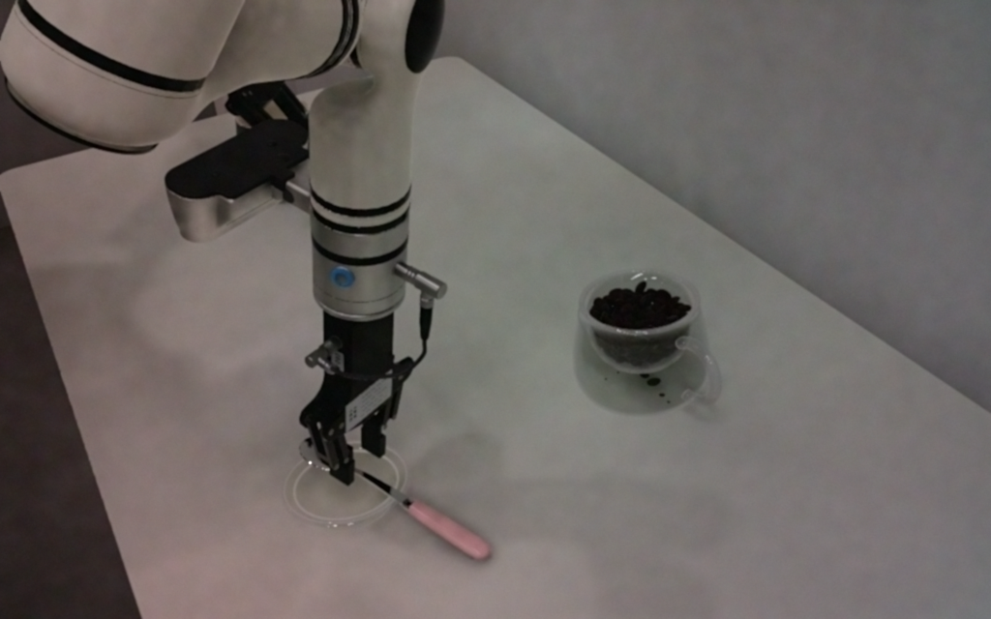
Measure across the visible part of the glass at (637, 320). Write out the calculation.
Real span ≈ 12.0 cm
Opposite edges: (628, 268), (655, 415)
Span in pixels = √((655 - 628)² + (415 - 268)²) = 149 px
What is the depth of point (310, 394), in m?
0.973
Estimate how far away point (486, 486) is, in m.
0.858
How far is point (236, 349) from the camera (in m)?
1.039
